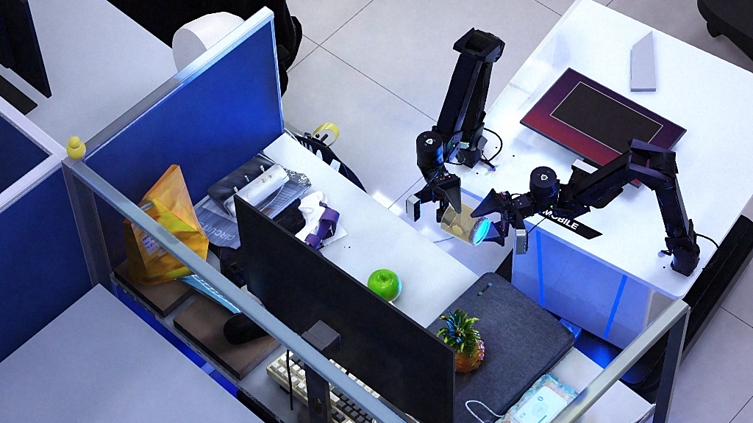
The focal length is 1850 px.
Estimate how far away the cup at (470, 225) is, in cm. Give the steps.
Actual size ≈ 11.2 cm
Edge pixels: (444, 212), (485, 234)
Apparent size = sqrt((485 - 444)^2 + (234 - 212)^2) = 47 px
Distance from the camera = focal length * actual size / apparent size = 1850 * 11.2 / 47 = 440.9 cm
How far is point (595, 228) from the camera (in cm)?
451.2
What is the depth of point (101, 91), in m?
4.819
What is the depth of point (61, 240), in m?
4.288
